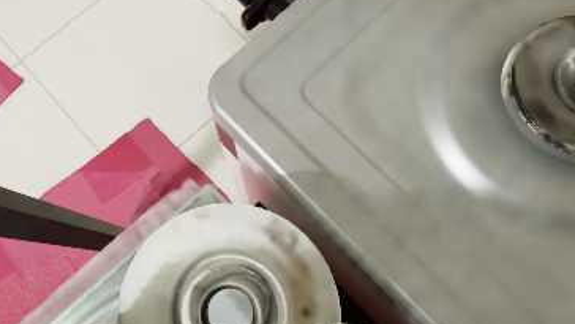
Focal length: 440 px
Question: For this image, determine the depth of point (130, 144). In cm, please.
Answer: 106.0 cm

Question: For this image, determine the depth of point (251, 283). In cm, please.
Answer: 14.0 cm

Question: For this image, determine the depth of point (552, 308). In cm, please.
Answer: 19.9 cm

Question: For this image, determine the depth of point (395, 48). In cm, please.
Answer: 23.2 cm

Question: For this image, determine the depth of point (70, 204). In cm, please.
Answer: 101.6 cm

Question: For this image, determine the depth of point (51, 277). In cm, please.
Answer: 97.3 cm

